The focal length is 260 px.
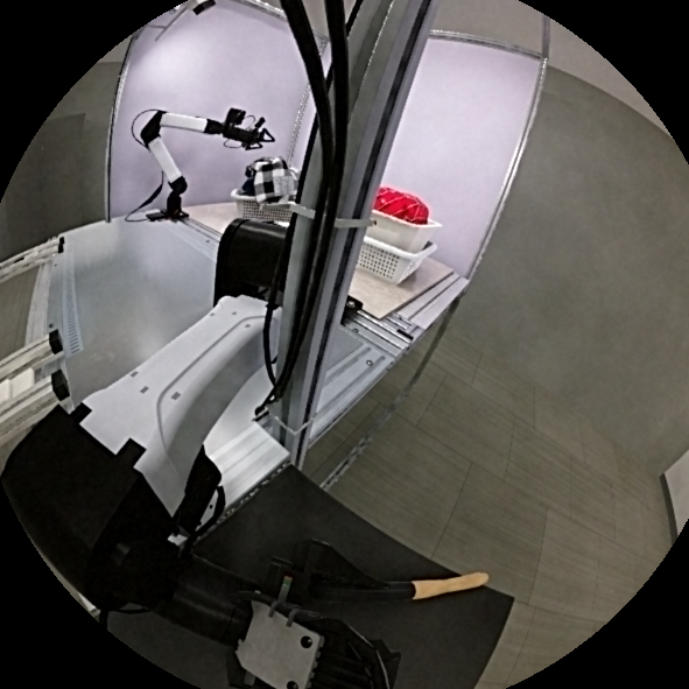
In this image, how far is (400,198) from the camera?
1.891 feet

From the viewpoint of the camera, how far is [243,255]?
21.0cm

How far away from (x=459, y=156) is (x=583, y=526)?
2136 millimetres

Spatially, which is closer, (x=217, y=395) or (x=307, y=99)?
(x=217, y=395)

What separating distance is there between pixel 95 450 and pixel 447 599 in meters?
0.29

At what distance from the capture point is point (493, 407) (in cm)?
154.2

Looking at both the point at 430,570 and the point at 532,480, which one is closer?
the point at 430,570

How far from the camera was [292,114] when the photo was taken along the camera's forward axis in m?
1.08

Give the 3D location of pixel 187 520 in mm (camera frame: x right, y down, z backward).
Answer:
(-105, 116, -123)

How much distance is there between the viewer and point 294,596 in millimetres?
99

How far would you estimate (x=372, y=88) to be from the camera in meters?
0.08

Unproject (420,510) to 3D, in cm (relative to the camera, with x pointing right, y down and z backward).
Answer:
(31.4, 70.0, -91.8)

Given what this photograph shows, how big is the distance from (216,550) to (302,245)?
0.25m

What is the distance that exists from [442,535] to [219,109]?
214.5 centimetres

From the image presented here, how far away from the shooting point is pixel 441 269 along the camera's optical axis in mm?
956

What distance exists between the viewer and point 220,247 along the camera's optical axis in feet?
0.68
